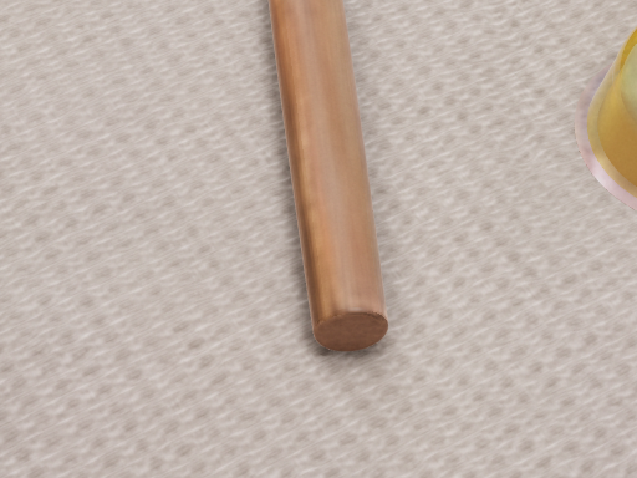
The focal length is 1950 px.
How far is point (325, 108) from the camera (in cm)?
68.4
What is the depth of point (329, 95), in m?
0.688
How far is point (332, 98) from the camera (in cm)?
68.7
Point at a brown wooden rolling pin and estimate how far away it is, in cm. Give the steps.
Pixel: (345, 254)
Opposite edges: (291, 178), (368, 168)
Apparent size = √((368 − 291)² + (178 − 168)²) = 78 px
Physical size ≈ 2.7 cm
Distance from the camera = focal length × physical size / apparent size = 1950 × 2.7 / 78 = 67.5 cm
